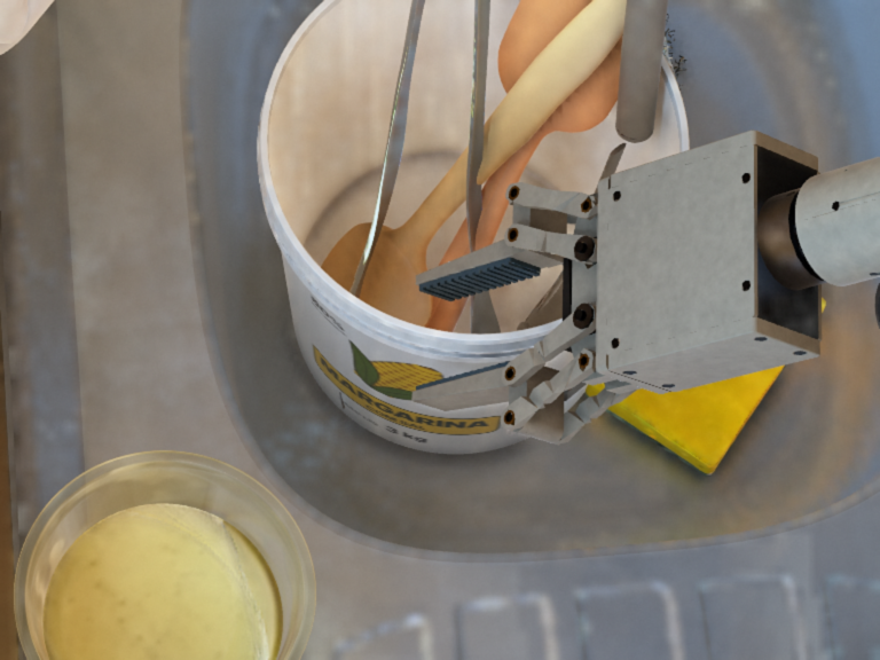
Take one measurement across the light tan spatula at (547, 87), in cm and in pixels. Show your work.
Actual size ≈ 2.2 cm
Endpoints: (526, 68), (562, 102)
Size in the image = √((562 − 526)² + (102 − 68)²) = 50 px
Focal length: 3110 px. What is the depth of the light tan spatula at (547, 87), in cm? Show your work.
Distance = focal length × actual size / size in the image = 3110 × 2.2 / 50 = 136.8 cm
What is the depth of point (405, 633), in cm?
133.4
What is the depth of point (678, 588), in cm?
134.5
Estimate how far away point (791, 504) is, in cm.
148.1
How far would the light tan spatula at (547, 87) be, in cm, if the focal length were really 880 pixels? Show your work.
Distance = focal length × actual size / size in the image = 880 × 2.2 / 50 = 38.7 cm
